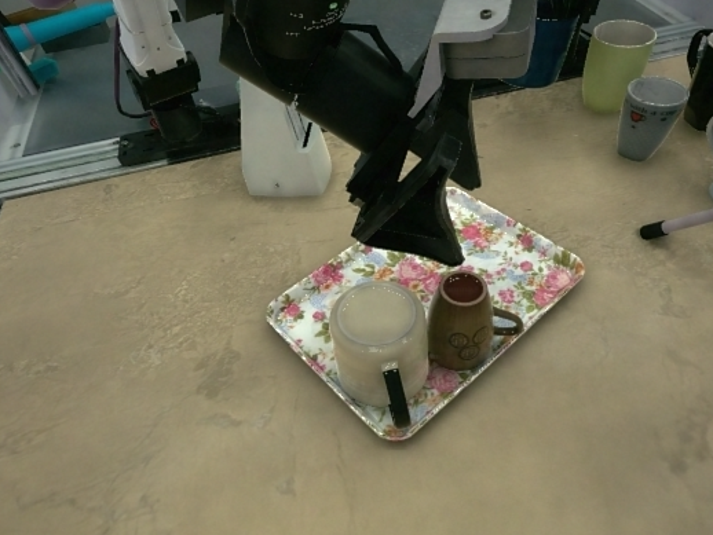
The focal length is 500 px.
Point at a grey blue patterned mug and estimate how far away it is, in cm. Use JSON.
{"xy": [653, 116], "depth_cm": 60.5}
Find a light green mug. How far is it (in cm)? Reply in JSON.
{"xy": [602, 84], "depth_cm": 70.8}
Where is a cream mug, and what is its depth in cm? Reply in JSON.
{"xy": [386, 315], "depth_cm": 42.7}
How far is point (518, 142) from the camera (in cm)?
71.7
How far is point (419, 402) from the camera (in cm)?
46.8
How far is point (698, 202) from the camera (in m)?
0.612
